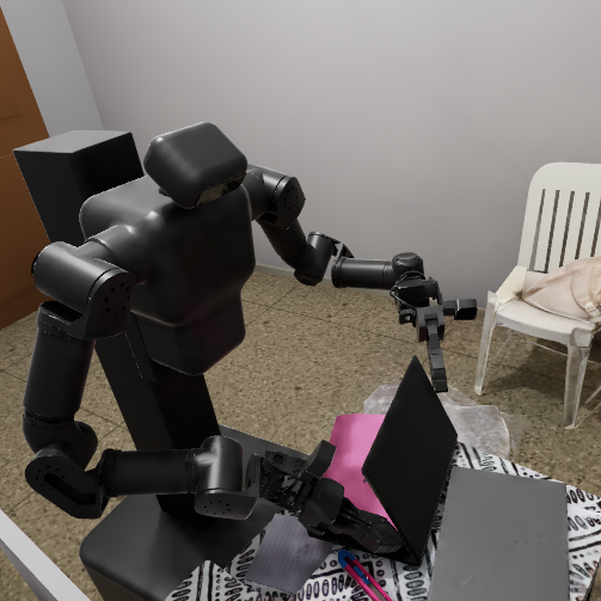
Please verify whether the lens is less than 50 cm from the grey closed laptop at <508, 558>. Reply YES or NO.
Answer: NO.
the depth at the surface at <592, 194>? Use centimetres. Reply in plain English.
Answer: Approximately 208.0 cm.
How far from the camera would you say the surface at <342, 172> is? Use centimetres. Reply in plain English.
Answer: Its depth is about 279.9 cm.
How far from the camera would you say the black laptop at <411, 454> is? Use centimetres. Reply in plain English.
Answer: Approximately 99.7 cm.
